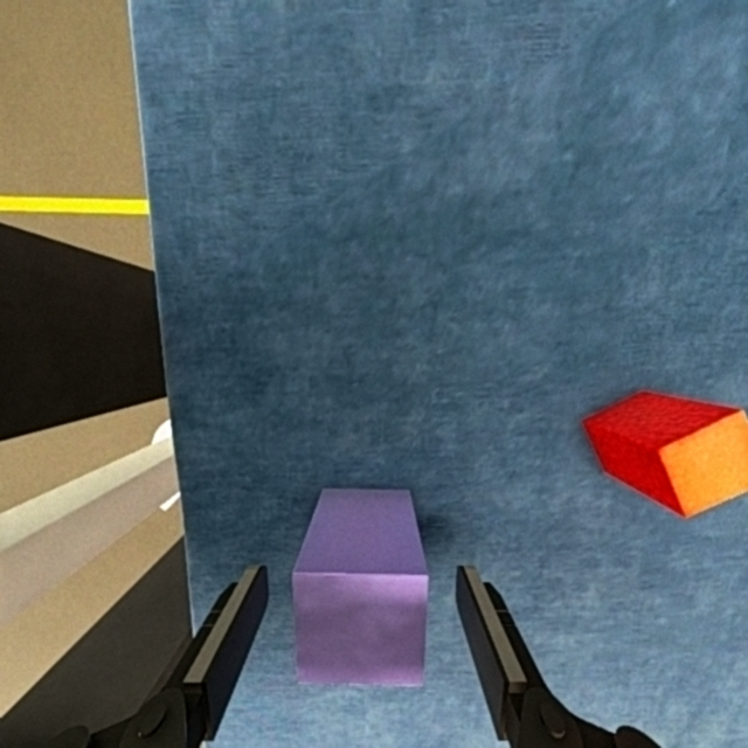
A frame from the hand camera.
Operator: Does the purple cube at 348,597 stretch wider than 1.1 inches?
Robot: yes
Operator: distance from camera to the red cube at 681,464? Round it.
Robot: 4 inches
